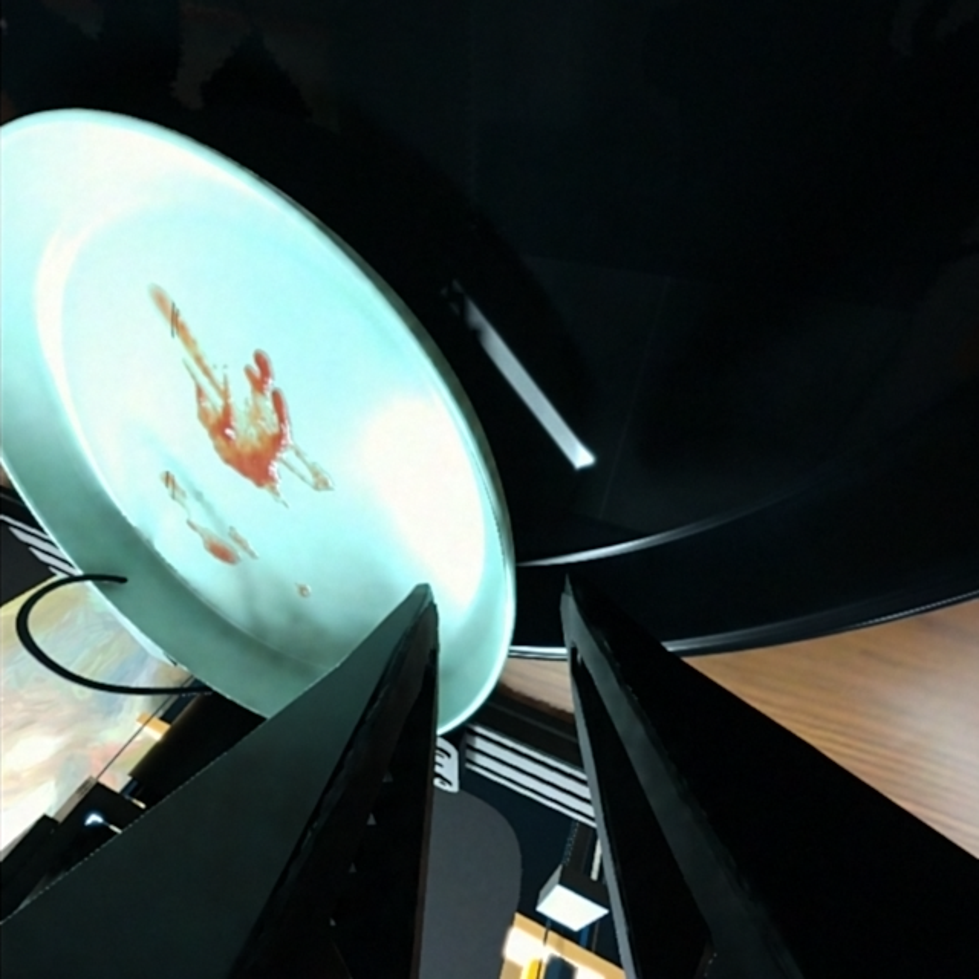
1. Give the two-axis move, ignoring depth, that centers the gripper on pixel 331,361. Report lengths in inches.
left 1.6, up 1.7
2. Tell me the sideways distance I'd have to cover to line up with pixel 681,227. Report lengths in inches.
right 1.2
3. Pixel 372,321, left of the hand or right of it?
left
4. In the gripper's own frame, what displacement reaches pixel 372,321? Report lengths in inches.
left 1.1, up 2.0, forward 1.4
